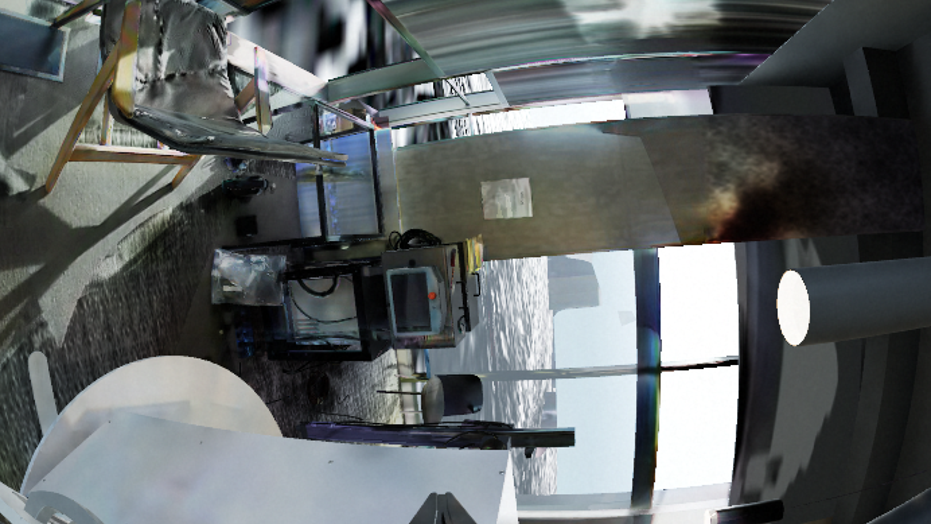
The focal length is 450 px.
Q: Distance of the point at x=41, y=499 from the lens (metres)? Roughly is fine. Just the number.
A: 0.21
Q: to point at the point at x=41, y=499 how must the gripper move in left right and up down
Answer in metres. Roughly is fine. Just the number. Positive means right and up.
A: (-0.28, -0.13)
